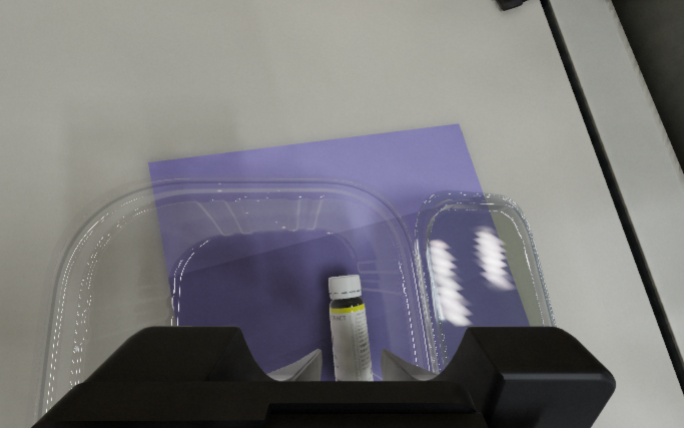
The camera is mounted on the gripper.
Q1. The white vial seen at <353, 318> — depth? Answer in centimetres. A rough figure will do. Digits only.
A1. 15

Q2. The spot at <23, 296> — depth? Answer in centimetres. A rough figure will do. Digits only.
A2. 14

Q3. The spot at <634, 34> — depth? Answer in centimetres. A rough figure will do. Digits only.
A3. 36

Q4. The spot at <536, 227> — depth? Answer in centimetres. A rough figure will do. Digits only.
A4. 24

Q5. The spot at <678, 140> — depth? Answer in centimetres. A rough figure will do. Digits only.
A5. 33

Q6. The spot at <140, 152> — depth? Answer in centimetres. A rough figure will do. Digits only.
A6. 17

